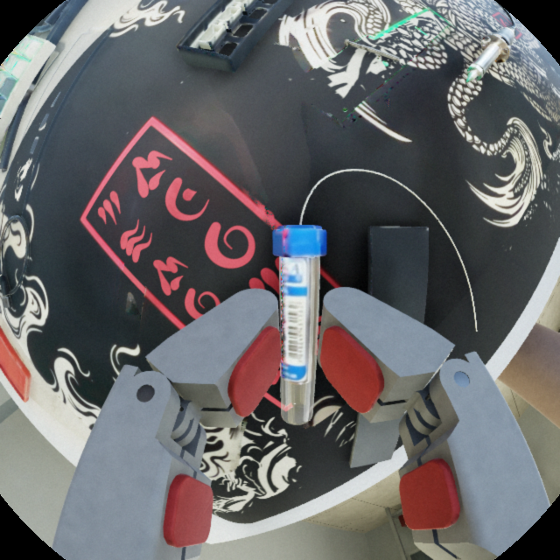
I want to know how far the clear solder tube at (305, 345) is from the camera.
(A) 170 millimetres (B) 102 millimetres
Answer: (B)
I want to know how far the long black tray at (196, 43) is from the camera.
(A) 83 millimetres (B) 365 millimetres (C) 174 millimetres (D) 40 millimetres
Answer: (A)
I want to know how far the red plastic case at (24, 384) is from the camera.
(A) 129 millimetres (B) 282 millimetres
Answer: (A)
